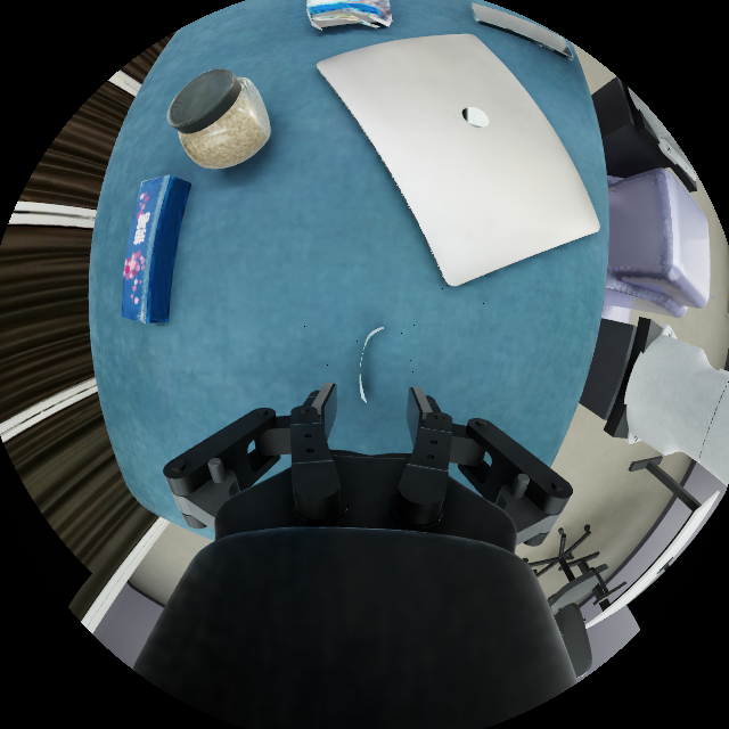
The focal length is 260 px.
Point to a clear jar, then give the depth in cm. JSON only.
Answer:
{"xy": [252, 133], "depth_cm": 14.6}

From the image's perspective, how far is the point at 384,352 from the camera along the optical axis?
24.5 centimetres

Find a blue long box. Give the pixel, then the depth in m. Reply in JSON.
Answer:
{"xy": [149, 304], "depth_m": 0.208}

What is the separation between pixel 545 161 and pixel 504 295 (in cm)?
16.1

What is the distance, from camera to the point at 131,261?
0.191 metres

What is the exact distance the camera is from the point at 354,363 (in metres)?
0.249

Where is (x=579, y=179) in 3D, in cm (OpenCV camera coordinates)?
(23.4, -20.2, 16.8)

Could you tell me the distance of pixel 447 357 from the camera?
24.4 cm

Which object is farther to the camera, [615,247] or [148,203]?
[615,247]

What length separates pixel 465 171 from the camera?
18.3 cm

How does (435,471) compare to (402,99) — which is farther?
(402,99)

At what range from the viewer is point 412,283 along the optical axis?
0.227 meters

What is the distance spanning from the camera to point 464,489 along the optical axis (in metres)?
0.069

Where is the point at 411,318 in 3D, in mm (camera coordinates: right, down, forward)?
(43, -42, 235)

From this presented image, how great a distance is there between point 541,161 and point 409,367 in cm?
26.3

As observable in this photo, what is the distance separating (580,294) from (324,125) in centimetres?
32.3

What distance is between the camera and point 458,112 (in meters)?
0.162

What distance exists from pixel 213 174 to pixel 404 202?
0.206 metres

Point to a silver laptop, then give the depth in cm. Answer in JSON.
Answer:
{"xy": [499, 211], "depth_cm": 19.1}

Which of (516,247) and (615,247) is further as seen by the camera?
(615,247)
